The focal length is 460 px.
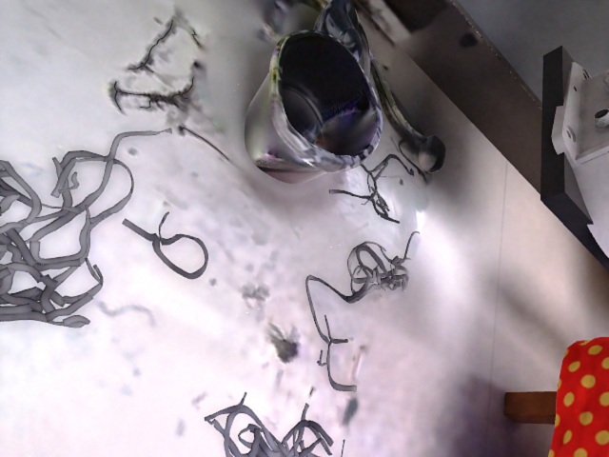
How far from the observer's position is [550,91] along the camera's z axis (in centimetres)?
45.4

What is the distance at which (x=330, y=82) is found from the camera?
1.605 feet

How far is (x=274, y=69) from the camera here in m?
0.397

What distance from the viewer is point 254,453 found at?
36.5cm

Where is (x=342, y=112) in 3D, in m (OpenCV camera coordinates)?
(0.041, -0.126, 0.503)

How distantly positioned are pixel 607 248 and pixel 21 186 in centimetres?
46.3

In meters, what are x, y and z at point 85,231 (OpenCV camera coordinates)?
(-0.159, 0.002, 0.335)

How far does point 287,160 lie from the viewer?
0.428m

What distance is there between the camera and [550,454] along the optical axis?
441mm

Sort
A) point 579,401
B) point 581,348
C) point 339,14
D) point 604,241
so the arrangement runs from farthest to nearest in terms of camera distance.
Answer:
point 339,14 > point 581,348 > point 579,401 > point 604,241

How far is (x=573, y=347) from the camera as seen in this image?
1.594 feet

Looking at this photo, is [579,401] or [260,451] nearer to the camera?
[260,451]

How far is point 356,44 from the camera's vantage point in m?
0.534

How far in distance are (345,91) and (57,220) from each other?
0.306 m

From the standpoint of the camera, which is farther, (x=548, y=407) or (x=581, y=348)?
(x=548, y=407)

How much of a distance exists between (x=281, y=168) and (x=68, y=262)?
20.3 cm

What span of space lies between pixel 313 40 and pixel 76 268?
0.958 ft

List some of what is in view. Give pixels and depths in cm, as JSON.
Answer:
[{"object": "looped dark grey strip", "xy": [157, 245], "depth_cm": 36.6}, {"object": "round open container", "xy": [287, 141], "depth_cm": 39.9}]
